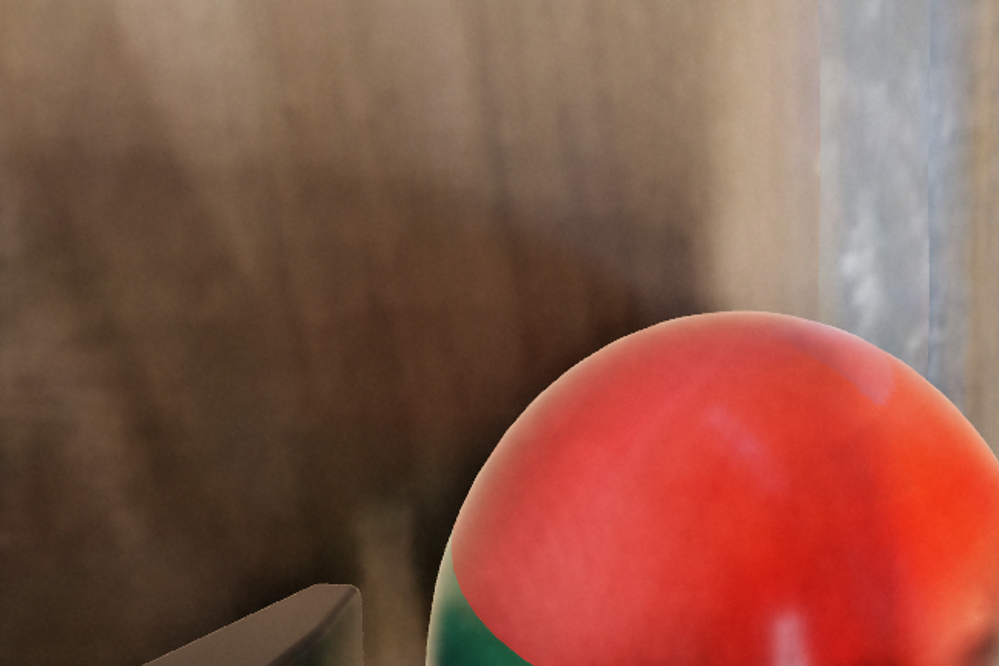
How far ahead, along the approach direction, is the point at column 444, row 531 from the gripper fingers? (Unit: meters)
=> 0.010
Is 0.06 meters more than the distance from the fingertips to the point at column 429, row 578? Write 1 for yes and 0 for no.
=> 1
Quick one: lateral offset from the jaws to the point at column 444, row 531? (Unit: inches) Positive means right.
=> -1.1
